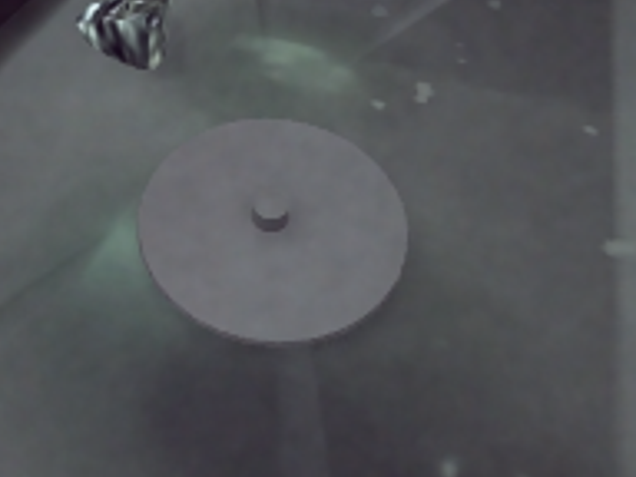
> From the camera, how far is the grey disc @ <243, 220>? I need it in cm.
26.1 cm
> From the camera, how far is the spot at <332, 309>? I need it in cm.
24.3 cm
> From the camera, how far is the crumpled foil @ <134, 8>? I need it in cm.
27.6 cm
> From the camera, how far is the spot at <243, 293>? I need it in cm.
24.3 cm
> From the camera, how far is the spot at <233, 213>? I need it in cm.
26.2 cm
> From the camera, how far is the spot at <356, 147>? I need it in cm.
28.7 cm
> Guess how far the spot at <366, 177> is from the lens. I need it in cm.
27.8 cm
